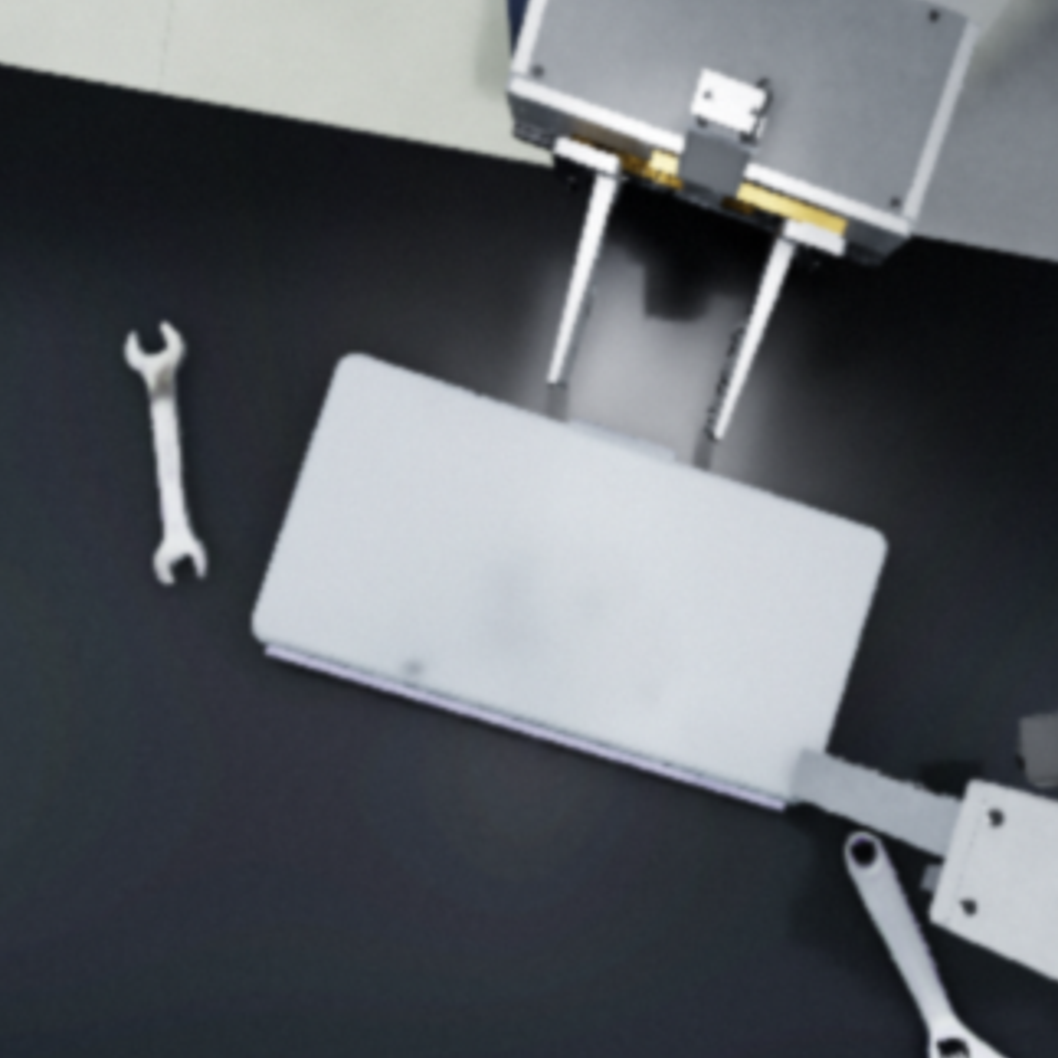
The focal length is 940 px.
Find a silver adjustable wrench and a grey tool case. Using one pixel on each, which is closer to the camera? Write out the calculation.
Silver adjustable wrench: at (876, 876), depth ≈ 43.2 cm
Grey tool case: at (447, 584), depth ≈ 38.0 cm
Depths: 38.0 < 43.2
Answer: grey tool case
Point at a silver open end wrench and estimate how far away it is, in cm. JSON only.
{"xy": [165, 427], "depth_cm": 40.0}
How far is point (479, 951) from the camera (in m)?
0.417
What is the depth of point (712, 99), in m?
0.354
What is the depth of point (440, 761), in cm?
41.6
